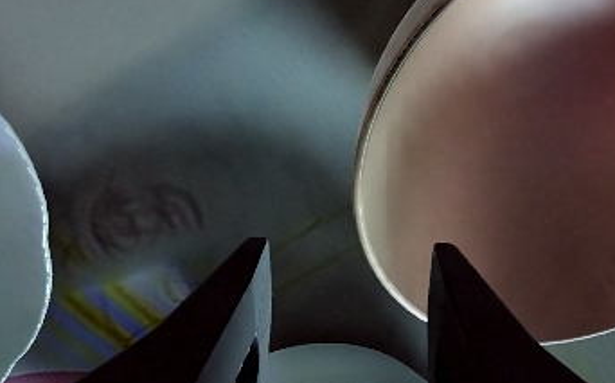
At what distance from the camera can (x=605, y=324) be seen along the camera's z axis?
19.6 centimetres

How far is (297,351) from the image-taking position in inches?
9.23

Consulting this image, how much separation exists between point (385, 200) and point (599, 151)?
6.7cm

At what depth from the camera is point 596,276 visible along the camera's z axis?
20.4 cm

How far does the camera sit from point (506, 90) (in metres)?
0.205

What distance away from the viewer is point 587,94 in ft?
0.680

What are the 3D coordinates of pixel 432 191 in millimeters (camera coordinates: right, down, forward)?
(32, 0, 202)

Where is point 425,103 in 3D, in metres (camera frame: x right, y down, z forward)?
(0.029, -0.022, 0.196)

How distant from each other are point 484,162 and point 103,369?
0.500ft

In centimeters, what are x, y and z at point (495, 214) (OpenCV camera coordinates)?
(5.0, 0.6, 21.0)

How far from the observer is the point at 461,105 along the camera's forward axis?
0.667ft

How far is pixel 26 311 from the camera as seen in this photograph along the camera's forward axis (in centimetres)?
20.2

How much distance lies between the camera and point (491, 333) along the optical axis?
84 millimetres

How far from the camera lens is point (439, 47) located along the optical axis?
7.46 inches

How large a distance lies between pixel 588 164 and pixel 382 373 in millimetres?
81
